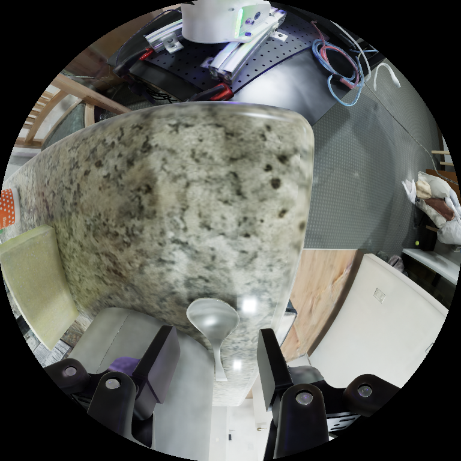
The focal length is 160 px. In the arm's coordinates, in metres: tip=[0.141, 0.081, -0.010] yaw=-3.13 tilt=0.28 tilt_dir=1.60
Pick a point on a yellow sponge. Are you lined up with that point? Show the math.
Yellow sponge: pixel (50, 250)
Spot straight below the gripper: (218, 310)
Gap right in the image ≈ -0.156 m
Gap up in the image ≈ 0.036 m
Image right, in the arm's axes = (cos(yaw), sin(yaw)) = (cos(-3.13), sin(-3.13)) = (-1.000, -0.012)
Image up, in the arm's axes = (-sin(yaw), cos(yaw)) = (0.012, -1.000)
Move = gap right * image right + gap up * image up = -0.156 * (-1.000, -0.012) + 0.036 * (0.012, -1.000) = (0.156, -0.034) m
Goal = tip + move = (0.141, 0.081) + (0.156, -0.034) = (0.297, 0.047) m
Length of the move = sqrt(0.156^2 + (-0.034)^2) = 0.160 m
Lined up (within 0.02 m)? 0.160 >= 0.02, so no
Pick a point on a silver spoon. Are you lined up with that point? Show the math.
Silver spoon: pixel (216, 318)
Spot straight below the gripper: (218, 310)
Gap right in the image ≈ -0.002 m
Gap up in the image ≈ -0.013 m
Image right, in the arm's axes = (cos(yaw), sin(yaw)) = (cos(-3.13), sin(-3.13)) = (-1.000, -0.012)
Image up, in the arm's axes = (-sin(yaw), cos(yaw)) = (0.012, -1.000)
Move = gap right * image right + gap up * image up = -0.002 * (-1.000, -0.012) + (-0.013) * (0.012, -1.000) = (0.002, 0.013) m
Goal = tip + move = (0.141, 0.081) + (0.002, 0.013) = (0.143, 0.094) m
Length of the move = sqrt(0.002^2 + 0.013^2) = 0.013 m
Lined up (within 0.02 m)? 0.013 < 0.02, so yes
